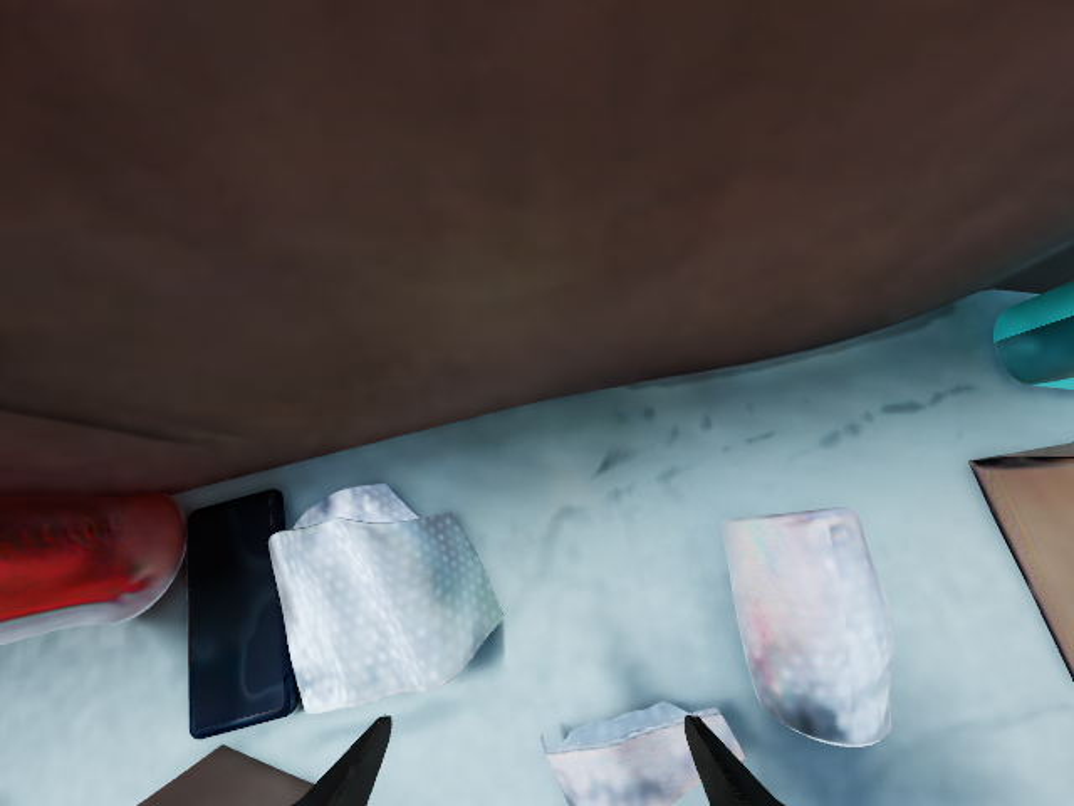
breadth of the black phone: 72 mm
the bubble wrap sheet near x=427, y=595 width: 148 mm
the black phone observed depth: 258 mm
